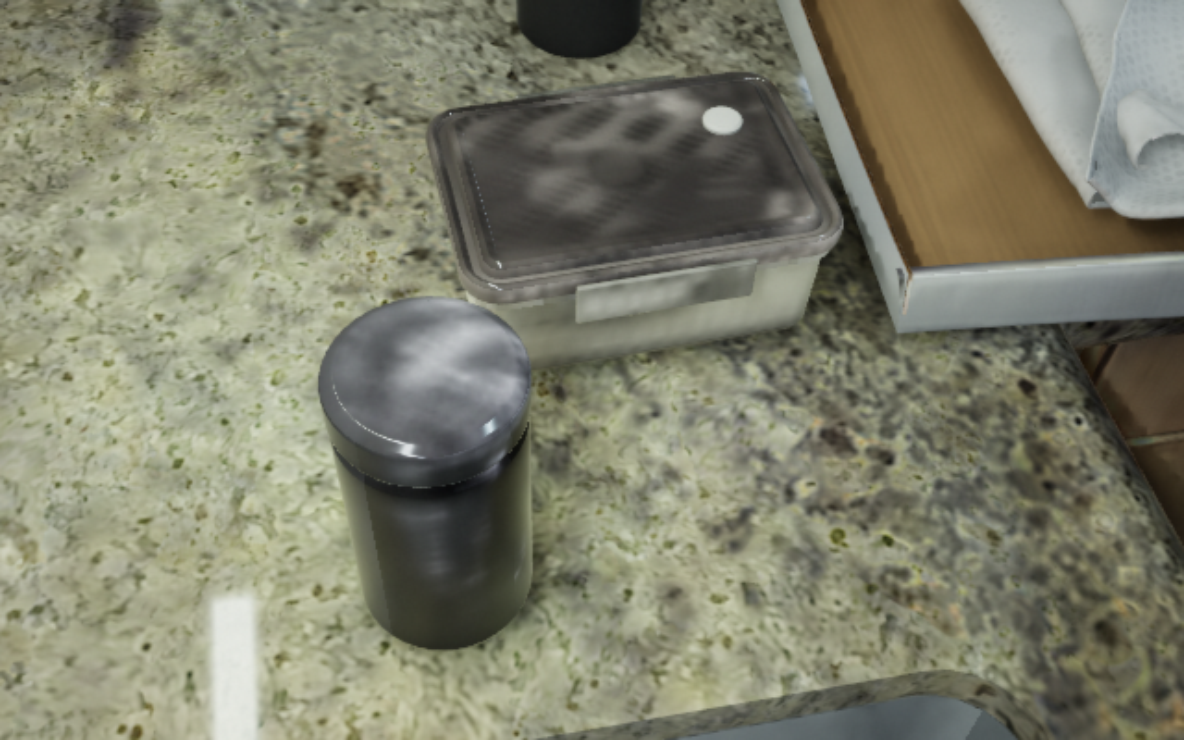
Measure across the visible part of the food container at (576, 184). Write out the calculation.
True size ≈ 16.5 cm
Edges: (451, 245), (826, 183)
Size in pixels = √((826 - 451)² + (245 - 183)²) = 380 px
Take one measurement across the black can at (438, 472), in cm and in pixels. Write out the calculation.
True size ≈ 6.3 cm
Edges: (337, 474), (530, 472)
Size in pixels = √((530 - 337)² + (474 - 472)²) = 193 px
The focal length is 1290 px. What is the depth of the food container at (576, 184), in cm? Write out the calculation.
Depth = focal length · true size / size in pixels = 1290 · 16.5 / 380 = 56.0 cm
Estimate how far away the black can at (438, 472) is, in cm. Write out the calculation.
Depth = focal length · true size / size in pixels = 1290 · 6.3 / 193 = 42.1 cm
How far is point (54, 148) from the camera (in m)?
0.66
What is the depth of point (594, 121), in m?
0.58
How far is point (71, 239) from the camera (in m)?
0.62
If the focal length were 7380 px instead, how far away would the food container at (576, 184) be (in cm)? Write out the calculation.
Depth = focal length · true size / size in pixels = 7380 · 16.5 / 380 = 320.4 cm
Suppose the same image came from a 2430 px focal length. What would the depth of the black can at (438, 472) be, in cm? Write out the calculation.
Depth = focal length · true size / size in pixels = 2430 · 6.3 / 193 = 79.3 cm
